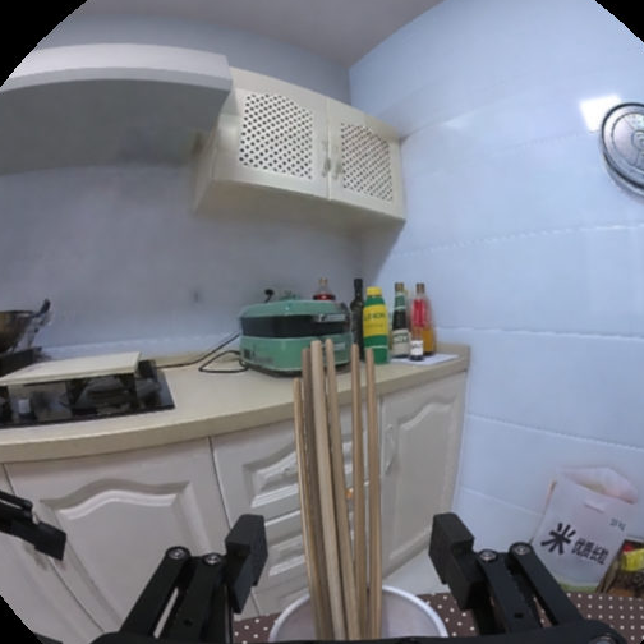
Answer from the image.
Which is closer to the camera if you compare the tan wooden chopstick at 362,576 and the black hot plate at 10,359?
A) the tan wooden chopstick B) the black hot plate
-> A
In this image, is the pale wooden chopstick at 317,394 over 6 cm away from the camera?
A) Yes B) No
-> A
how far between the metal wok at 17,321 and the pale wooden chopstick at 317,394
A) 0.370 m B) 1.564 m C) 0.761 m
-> C
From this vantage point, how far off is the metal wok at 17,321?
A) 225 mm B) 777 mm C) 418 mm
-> C
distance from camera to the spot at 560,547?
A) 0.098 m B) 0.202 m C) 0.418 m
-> C
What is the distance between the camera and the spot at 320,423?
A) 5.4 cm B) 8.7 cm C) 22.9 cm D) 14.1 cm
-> D
